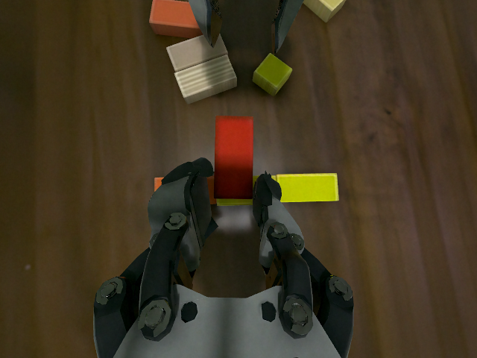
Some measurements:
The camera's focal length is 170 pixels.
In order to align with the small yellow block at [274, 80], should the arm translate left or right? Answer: right
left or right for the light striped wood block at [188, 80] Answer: left
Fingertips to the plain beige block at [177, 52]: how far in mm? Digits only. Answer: 157
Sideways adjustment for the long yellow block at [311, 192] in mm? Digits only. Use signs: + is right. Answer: +77
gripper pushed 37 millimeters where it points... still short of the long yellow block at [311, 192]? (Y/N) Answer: N
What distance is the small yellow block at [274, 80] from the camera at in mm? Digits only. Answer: 182
